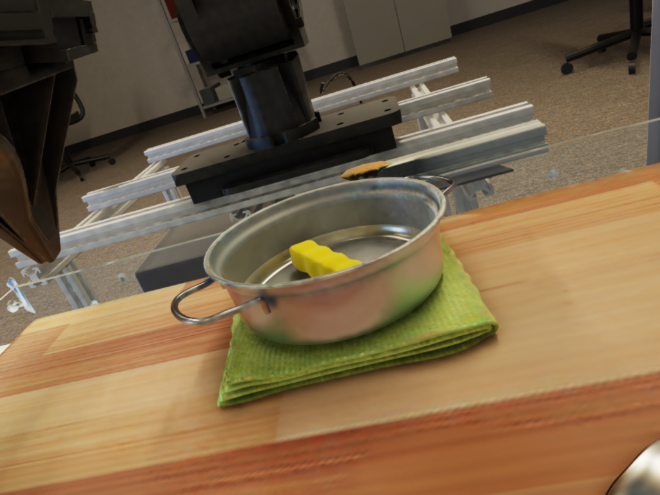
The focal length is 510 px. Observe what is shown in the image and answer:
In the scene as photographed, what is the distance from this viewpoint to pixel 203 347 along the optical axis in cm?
22.5

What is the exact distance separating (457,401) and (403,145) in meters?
0.293

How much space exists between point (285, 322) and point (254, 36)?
0.264 metres

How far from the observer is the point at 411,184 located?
223mm

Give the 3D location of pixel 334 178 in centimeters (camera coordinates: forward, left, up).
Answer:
(43.1, -0.4, 5.9)

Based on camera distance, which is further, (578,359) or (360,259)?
(360,259)

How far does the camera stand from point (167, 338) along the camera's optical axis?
242mm

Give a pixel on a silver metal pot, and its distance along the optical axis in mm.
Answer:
(255,253), 236 mm

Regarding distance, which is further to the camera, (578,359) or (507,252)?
(507,252)

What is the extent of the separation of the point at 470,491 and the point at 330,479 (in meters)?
0.038

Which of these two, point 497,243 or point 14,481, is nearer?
point 14,481

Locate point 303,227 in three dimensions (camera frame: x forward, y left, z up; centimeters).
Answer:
(25.0, 1.3, 1.0)

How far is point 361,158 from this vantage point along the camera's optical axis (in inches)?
15.95

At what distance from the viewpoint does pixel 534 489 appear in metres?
0.122

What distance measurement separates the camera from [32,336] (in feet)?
0.950

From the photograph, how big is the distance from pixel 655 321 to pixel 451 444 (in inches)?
3.04

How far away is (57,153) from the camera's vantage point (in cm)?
19.9

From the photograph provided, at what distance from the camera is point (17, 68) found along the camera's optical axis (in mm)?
136
